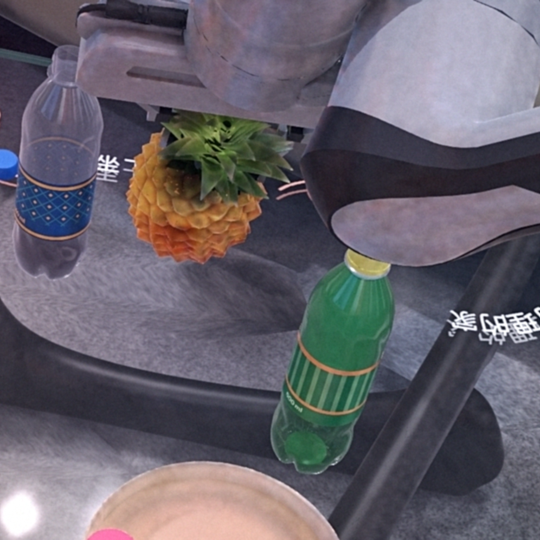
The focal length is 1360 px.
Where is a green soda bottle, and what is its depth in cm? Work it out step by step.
Location: (337, 308)
Endpoints: (292, 352), (374, 377)
Apparent size = sqrt((374 - 292)^2 + (377 - 352)^2) = 86 px
Actual size: about 6.3 cm
Distance from the camera = focal length * actual size / apparent size = 1360 * 6.3 / 86 = 99.6 cm
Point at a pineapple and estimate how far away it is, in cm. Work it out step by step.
Location: (206, 175)
Endpoints: (149, 141), (252, 219)
Apparent size = sqrt((252 - 149)^2 + (219 - 141)^2) = 129 px
Actual size: about 9.3 cm
Distance from the camera = focal length * actual size / apparent size = 1360 * 9.3 / 129 = 98.0 cm
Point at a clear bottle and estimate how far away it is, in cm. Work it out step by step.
Location: (70, 172)
Endpoints: (19, 157), (97, 167)
Apparent size = sqrt((97 - 19)^2 + (167 - 157)^2) = 79 px
Actual size: about 6.3 cm
Distance from the camera = focal length * actual size / apparent size = 1360 * 6.3 / 79 = 108.5 cm
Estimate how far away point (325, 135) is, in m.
0.633
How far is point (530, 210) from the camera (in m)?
0.600
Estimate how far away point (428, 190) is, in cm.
60.6
